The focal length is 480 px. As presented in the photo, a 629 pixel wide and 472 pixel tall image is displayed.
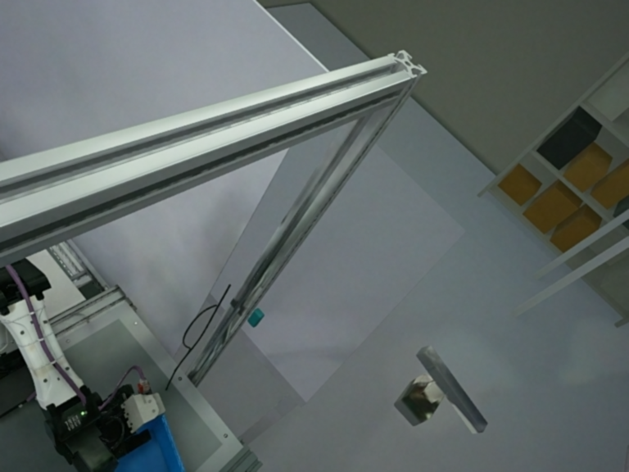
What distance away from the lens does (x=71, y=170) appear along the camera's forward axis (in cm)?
28.7

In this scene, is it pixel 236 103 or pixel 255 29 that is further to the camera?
pixel 255 29

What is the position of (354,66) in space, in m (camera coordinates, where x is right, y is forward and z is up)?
(0.041, 0.490, 0.174)

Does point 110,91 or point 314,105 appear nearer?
point 314,105

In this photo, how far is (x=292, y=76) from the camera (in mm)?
646

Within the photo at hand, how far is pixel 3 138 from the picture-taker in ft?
4.490

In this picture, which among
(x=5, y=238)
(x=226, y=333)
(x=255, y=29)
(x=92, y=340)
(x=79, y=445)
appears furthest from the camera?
(x=92, y=340)

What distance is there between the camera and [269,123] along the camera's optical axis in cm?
37.8

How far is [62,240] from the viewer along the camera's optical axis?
28.7cm

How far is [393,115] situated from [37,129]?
1.014m

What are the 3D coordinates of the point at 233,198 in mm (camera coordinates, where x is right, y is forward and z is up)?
(-142, 836, 65)

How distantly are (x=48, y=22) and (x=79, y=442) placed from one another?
2.656 ft

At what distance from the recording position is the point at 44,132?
118.7 centimetres

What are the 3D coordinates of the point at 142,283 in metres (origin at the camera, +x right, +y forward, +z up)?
(-0.438, 1.209, -0.122)

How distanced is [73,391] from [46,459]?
36.4 cm

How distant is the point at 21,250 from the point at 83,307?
1.080m

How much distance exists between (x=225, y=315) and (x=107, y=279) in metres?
0.515

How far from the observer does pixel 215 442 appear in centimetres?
117.7

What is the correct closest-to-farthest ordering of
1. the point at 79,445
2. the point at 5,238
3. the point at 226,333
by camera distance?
the point at 5,238
the point at 79,445
the point at 226,333

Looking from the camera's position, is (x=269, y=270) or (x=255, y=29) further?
(x=269, y=270)

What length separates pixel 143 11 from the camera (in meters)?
0.776

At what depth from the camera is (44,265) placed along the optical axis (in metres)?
1.251

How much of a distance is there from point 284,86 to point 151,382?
0.999 metres
